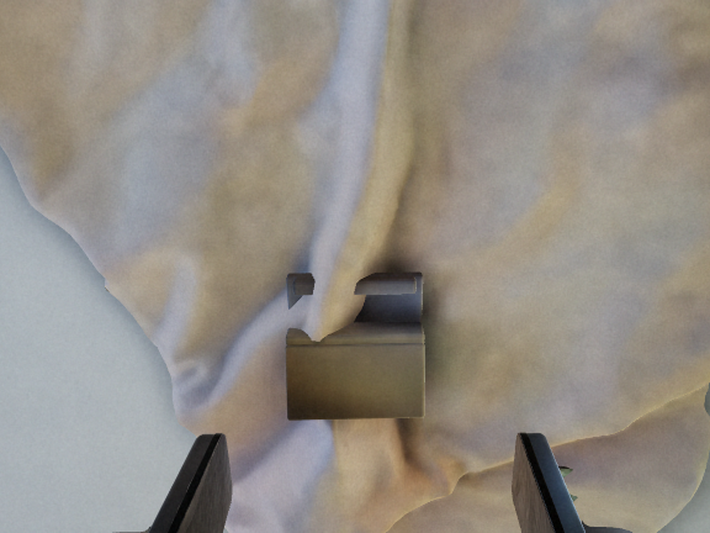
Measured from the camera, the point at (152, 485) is 22.2 cm away.
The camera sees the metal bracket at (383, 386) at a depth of 16.8 cm.
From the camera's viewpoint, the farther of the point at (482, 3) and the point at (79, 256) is the point at (79, 256).
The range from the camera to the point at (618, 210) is 16.3 cm.
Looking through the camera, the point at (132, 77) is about 16.3 cm away.
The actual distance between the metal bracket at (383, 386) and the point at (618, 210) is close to 9.0 cm.
